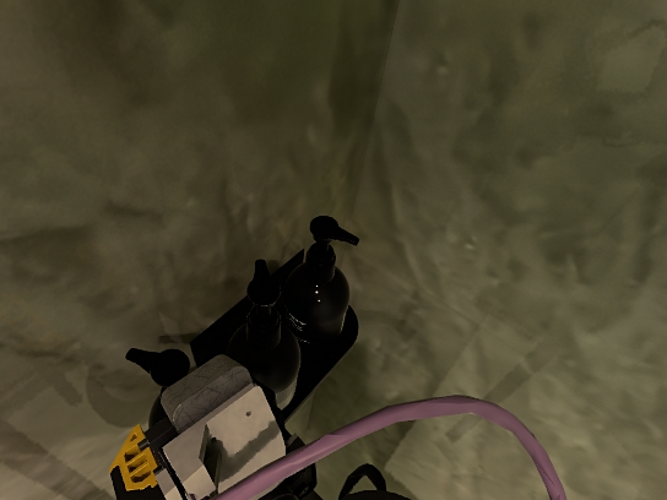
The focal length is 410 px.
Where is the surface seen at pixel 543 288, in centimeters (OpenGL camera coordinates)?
(19.2, -3.6, -41.0)

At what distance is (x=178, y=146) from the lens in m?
0.22

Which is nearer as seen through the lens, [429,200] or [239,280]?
[239,280]

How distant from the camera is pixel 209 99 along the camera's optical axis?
22.5cm

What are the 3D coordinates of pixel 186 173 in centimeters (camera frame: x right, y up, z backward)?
(-9.1, 4.7, -24.1)

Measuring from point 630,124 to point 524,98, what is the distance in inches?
2.67

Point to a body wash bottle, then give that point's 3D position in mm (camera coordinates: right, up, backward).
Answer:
(319, 325), at (-16, -74, -404)

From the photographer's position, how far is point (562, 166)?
33.7 centimetres

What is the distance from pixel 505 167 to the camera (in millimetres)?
364

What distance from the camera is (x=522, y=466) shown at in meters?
0.59

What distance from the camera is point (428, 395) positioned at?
637 millimetres

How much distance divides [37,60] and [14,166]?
0.146 feet

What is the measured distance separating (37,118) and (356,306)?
0.52 metres

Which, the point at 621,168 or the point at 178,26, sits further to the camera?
the point at 621,168

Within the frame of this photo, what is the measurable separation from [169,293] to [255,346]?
0.268 ft

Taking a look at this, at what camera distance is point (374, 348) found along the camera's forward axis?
660mm

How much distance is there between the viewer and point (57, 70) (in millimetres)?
151

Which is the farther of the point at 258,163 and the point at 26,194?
the point at 258,163
